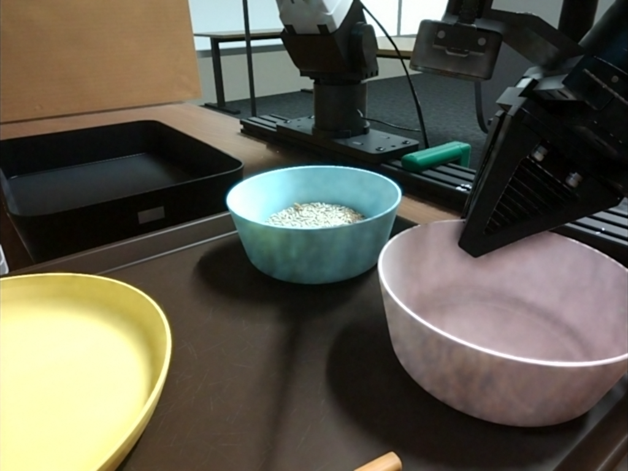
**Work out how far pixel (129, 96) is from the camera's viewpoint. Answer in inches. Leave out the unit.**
35.1

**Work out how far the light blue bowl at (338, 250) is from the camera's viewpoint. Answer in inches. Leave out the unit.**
11.1

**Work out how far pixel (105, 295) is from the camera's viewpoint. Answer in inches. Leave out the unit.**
10.8

